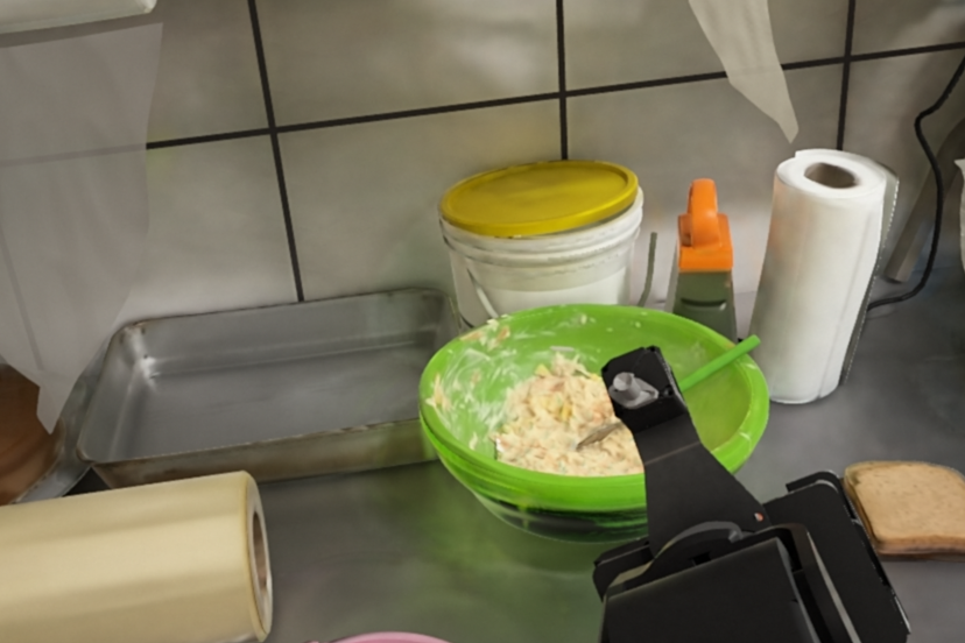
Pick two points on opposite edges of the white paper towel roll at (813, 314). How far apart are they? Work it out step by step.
Actual size ~ 23.0 cm
Edge pixels: (798, 402), (841, 151)
Apparent size = sqrt((841 - 798)**2 + (402 - 151)**2) = 255 px
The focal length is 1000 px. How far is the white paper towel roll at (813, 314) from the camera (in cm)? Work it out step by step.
Distance from the camera = focal length * actual size / apparent size = 1000 * 23.0 / 255 = 90.2 cm
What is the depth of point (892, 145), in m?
1.071
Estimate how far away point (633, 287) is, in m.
1.118
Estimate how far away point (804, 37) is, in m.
1.013
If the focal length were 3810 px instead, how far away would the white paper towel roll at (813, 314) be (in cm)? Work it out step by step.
Distance from the camera = focal length * actual size / apparent size = 3810 * 23.0 / 255 = 343.6 cm
